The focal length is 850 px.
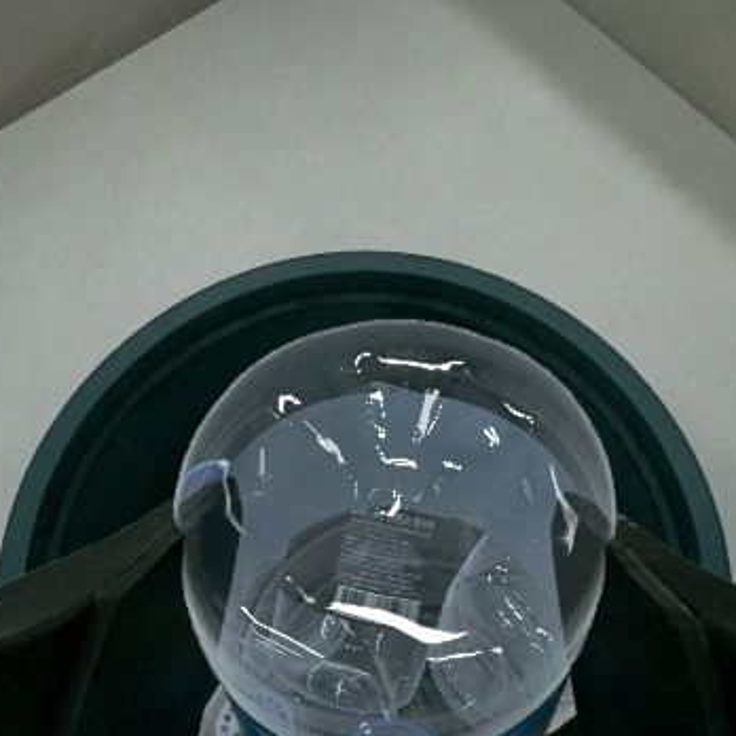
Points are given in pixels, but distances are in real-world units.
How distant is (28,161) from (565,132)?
400 mm

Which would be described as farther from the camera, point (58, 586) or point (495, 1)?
point (495, 1)

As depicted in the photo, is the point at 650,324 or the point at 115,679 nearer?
the point at 115,679

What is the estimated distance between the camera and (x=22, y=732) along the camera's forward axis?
73 mm

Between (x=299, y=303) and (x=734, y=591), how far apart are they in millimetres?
241

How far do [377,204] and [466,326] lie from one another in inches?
12.88

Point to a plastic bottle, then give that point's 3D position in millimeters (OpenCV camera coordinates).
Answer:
[398,457], at (5, 14, 130)

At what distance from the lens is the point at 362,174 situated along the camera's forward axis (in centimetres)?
64.0

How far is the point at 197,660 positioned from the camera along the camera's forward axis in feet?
0.411

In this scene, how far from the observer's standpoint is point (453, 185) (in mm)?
636

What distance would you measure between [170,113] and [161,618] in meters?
0.616

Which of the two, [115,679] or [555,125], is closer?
[115,679]

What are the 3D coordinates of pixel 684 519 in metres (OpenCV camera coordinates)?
(0.103, 0.049, 0.275)

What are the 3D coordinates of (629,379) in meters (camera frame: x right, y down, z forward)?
(0.089, 0.004, 0.291)

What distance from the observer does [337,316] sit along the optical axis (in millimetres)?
326

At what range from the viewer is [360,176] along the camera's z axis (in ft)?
2.098

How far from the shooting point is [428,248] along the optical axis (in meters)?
0.612

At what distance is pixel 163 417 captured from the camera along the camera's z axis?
32.2 cm
